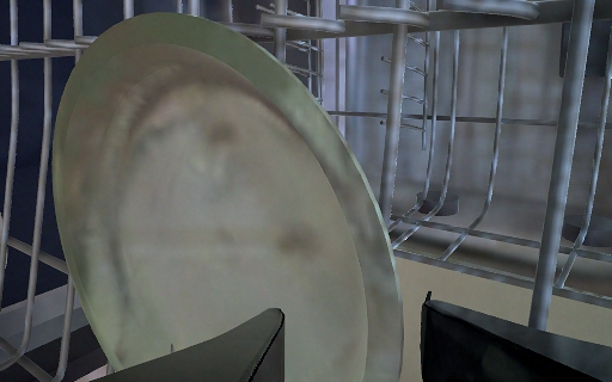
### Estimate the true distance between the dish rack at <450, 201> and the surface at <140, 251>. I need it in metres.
about 0.289 metres

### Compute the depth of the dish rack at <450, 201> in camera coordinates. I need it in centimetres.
about 39.0 centimetres

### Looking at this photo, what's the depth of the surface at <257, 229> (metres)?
about 0.123 metres

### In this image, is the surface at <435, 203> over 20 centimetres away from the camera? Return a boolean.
true

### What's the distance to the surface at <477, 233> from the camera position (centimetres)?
about 33.2 centimetres

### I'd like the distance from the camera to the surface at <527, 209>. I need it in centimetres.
about 39.9 centimetres

